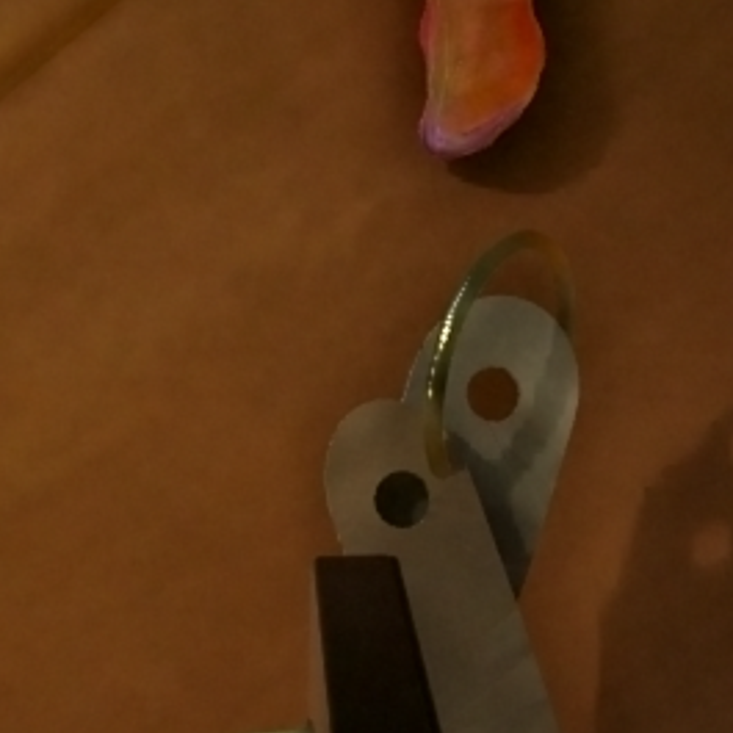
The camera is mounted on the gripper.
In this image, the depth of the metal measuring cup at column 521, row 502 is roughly 20.6 centimeters.
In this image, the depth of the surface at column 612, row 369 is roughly 23.8 centimeters.
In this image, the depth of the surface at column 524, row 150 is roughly 23.8 centimeters.
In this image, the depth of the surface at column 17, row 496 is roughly 22.7 centimeters.
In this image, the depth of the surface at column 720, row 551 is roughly 23.9 centimeters.
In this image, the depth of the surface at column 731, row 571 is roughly 23.9 centimeters.
